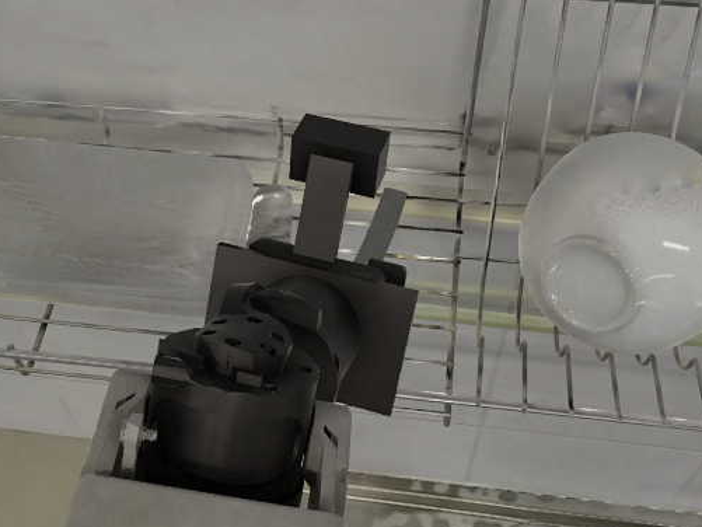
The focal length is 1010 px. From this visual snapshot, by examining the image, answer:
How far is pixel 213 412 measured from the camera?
0.351m

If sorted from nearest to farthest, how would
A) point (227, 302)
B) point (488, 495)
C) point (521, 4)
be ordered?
point (227, 302) < point (521, 4) < point (488, 495)

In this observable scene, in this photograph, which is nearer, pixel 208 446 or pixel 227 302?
pixel 208 446

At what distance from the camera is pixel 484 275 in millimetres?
696

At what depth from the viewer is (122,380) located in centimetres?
37.2

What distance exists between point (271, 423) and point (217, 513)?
0.143 ft

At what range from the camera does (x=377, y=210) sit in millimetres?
713

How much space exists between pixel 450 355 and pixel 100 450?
34.5 cm

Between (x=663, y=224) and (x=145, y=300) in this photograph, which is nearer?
(x=663, y=224)

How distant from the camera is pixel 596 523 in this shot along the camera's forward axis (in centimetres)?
127.4

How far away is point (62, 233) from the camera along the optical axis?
657 millimetres

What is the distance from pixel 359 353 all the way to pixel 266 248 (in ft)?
0.238

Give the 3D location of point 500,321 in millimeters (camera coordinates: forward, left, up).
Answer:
(858, -127, -49)

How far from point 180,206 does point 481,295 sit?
215 mm

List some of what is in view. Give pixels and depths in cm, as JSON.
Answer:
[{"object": "white bowl", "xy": [627, 275], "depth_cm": 57.0}, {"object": "white tray", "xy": [149, 241], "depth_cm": 65.6}]

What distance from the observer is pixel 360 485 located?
1291 millimetres

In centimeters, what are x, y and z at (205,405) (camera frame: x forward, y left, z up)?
(35.1, 5.1, -5.0)

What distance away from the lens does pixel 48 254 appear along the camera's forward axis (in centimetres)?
64.7
